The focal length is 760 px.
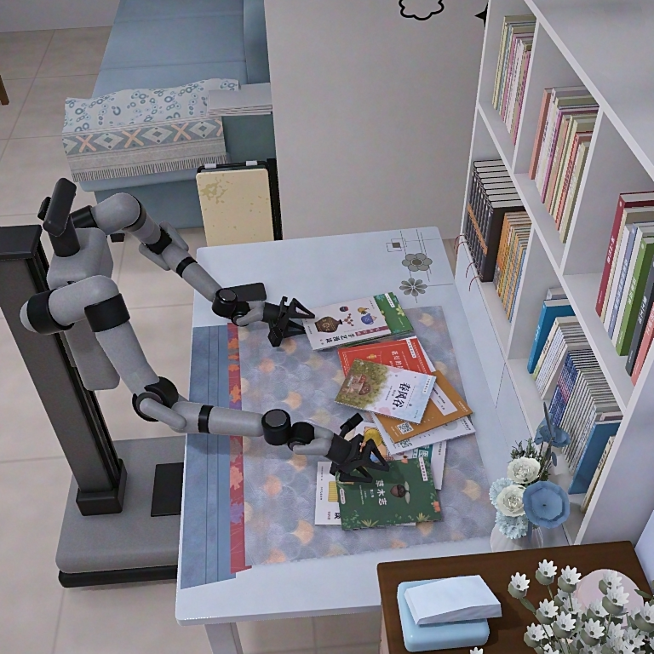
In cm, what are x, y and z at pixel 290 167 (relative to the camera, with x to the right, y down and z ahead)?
(-16.0, -70.6, 335.4)

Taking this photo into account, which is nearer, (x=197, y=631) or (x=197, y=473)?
(x=197, y=473)

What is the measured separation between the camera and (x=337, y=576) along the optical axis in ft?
5.405

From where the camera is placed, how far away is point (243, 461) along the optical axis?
6.144 feet

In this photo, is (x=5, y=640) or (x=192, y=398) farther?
(x=5, y=640)

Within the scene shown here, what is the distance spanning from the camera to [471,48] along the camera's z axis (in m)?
3.047

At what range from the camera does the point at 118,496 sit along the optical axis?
7.777 ft

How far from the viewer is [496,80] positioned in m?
1.860

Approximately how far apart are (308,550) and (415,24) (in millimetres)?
2139

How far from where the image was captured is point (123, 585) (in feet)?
8.001

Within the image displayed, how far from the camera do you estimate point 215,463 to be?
1.871 meters

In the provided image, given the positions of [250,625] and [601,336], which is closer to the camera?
[601,336]

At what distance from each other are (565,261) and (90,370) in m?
1.196

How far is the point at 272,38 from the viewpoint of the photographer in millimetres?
2950

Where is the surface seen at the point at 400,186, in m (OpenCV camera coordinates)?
(0.337, -0.645, 3.471)

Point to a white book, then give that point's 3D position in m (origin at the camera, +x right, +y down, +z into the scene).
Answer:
[364,318], at (0.110, -0.023, 2.192)

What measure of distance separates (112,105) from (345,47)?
109.7cm

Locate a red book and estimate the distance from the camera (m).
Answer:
(398, 352), 2.108 m

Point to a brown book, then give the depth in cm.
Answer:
(444,404), 196.3 cm

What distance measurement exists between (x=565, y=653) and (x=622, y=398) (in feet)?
1.452
